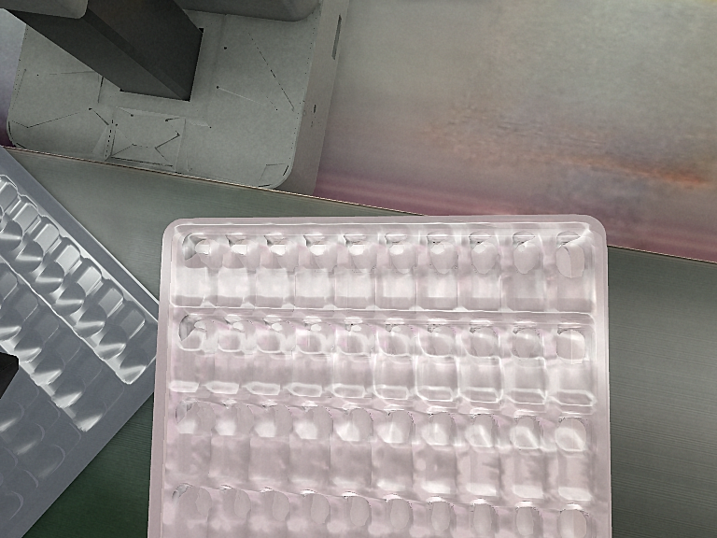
Q1. What's the distance to point (x=164, y=22) from the camera position, in mm?
A1. 942 mm

Q2. What's the distance to point (x=622, y=15) from the camera position, in mm?
A2. 1241 mm

Q3. What's the distance to point (x=444, y=96) from the camera position, in mm?
A3. 1273 mm

Q4. What's the distance to point (x=88, y=143) from the camera position, in mm?
A4. 1085 mm

Q5. What's the distance to point (x=298, y=41) from the camera position, in mm?
A5. 1050 mm

Q6. What's the distance to point (x=669, y=5) from the camera position, in mm?
A6. 1231 mm

